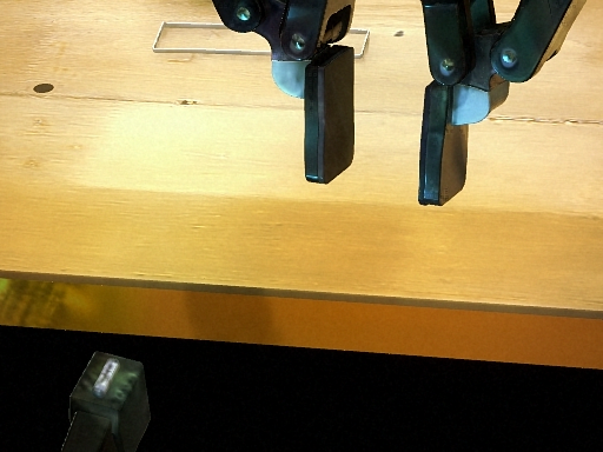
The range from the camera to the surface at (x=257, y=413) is 1.93 metres.
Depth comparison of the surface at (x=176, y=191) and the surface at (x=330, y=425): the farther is the surface at (x=330, y=425).
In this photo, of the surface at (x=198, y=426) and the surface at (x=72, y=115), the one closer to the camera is the surface at (x=72, y=115).
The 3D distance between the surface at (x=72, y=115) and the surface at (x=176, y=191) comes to 0.09 metres.
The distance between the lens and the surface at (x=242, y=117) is 0.97 metres.
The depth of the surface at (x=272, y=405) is 1.92 metres.
